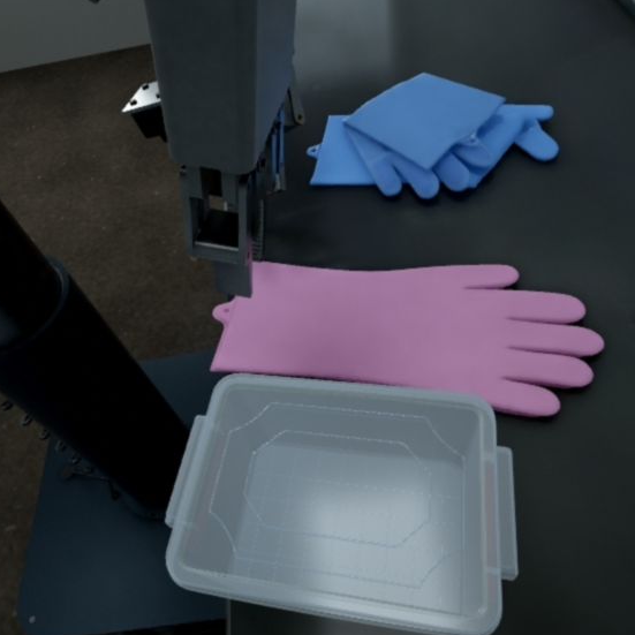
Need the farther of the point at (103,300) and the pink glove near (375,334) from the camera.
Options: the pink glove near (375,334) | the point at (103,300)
the point at (103,300)
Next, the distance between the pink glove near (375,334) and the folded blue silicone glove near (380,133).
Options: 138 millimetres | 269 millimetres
269 millimetres
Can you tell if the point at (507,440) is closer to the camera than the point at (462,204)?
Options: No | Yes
Yes
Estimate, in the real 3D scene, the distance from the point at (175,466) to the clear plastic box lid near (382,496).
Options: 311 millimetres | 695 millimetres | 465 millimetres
695 millimetres
